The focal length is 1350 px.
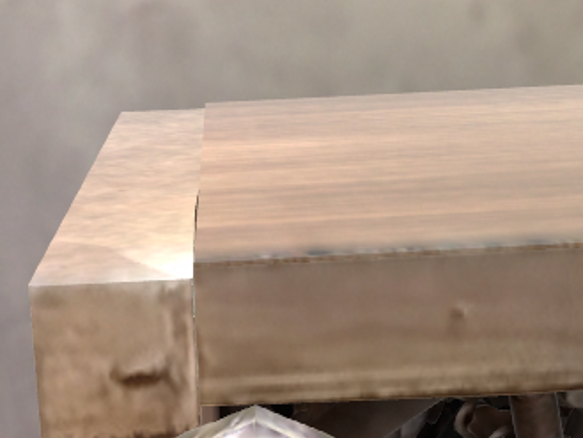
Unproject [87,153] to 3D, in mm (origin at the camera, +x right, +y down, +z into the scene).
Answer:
(-59, -19, 394)

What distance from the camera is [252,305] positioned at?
0.665 ft

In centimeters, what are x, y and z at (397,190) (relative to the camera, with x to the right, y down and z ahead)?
(2.0, -0.5, 25.1)

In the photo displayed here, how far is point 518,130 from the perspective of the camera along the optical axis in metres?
0.32

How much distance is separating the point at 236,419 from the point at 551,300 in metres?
0.07

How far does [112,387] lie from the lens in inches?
7.96

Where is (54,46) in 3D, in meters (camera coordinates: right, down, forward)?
(-0.068, -0.049, 0.387)

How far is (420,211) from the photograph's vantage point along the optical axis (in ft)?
0.76

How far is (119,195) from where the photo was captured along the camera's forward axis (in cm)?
26.5

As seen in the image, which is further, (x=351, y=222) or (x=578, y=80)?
(x=578, y=80)

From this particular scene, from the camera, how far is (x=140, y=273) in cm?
20.3

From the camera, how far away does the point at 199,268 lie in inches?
7.93

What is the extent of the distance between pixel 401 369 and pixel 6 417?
22.9 centimetres

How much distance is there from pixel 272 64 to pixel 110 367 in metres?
0.20

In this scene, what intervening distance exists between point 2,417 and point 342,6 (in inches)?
6.29

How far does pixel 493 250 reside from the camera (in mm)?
204

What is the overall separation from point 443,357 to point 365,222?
0.03m

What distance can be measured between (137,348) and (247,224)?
0.04m

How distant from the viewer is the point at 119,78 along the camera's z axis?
15.35 inches
